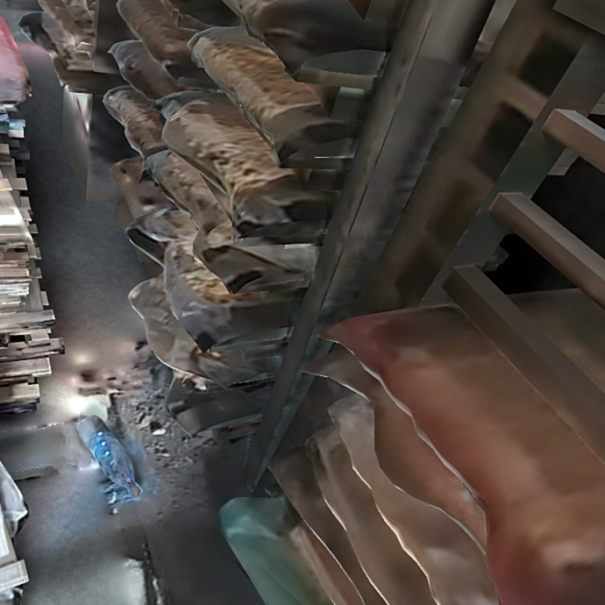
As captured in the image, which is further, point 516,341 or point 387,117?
point 387,117

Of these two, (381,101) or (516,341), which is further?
(381,101)

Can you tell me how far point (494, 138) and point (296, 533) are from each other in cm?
49.4

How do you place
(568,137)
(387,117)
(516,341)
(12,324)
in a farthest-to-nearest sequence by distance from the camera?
(12,324), (387,117), (516,341), (568,137)

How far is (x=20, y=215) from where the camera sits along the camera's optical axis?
799 mm

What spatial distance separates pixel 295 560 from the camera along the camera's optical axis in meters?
0.678

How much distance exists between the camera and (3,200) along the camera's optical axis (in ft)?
2.673

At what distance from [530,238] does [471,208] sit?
0.060 m

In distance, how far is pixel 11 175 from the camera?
0.990m

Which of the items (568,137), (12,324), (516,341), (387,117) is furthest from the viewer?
(12,324)

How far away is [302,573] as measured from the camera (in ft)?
2.197

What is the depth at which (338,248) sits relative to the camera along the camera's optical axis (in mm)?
710

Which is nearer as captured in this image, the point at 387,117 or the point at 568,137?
the point at 568,137

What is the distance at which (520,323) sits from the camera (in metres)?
0.528

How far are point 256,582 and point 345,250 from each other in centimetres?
40.6

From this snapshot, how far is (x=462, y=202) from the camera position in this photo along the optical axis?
537 millimetres

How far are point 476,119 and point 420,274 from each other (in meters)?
0.146

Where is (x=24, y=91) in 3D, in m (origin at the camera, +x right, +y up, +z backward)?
(-0.575, 0.433, -1.196)

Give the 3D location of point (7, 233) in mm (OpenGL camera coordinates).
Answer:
(-393, 91, -757)

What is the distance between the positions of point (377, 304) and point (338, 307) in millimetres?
136

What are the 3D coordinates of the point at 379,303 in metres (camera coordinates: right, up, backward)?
(0.082, -0.003, -0.635)

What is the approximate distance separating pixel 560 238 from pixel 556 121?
89 mm

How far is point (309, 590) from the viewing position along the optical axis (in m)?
0.658
